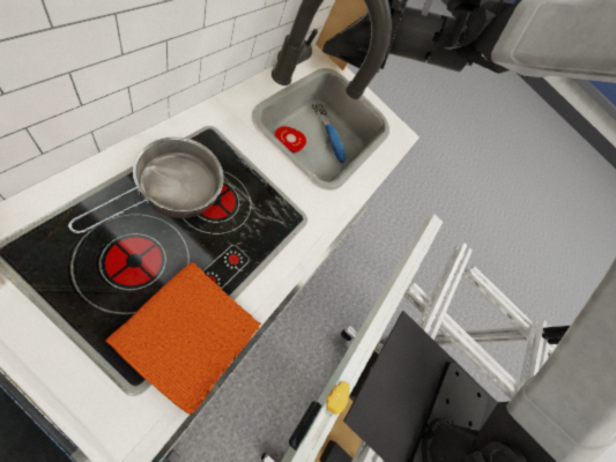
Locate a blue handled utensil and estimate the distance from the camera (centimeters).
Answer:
(335, 136), 55.9 centimeters

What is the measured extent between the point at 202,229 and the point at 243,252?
55 millimetres

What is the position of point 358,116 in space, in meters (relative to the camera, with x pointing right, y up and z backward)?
(0.100, 0.231, -0.578)

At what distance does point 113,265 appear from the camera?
0.28 meters

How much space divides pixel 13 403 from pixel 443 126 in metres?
2.15

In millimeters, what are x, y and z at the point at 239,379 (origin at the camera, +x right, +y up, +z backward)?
(-210, -452, -861)

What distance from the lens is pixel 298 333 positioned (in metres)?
0.99

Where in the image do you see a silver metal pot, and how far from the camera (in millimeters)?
[175, 180], 340 millimeters

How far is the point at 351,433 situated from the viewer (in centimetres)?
85.4

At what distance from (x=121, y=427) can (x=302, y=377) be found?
0.78 m

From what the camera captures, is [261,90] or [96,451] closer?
[96,451]

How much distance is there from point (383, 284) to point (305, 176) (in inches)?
35.31

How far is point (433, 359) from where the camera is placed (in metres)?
0.40

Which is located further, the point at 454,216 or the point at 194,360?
the point at 454,216

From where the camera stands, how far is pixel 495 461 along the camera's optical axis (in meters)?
0.26

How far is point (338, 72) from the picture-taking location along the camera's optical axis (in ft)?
1.84

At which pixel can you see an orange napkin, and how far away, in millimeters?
(213,330), 290 millimeters

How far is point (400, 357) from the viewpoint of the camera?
1.231 ft

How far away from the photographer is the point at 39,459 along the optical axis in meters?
0.33

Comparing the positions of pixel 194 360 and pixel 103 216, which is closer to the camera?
pixel 194 360
